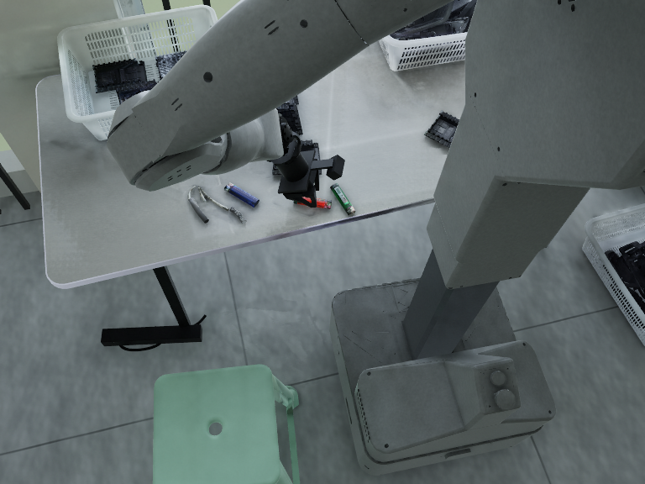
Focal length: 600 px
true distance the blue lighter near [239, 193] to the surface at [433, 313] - 0.53 m
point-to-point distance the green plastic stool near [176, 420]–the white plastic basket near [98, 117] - 0.70 m
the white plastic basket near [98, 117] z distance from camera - 1.31 m
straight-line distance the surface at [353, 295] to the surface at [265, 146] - 0.85 m
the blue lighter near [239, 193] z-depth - 1.35 m
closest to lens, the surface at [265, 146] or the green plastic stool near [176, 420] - The surface at [265, 146]
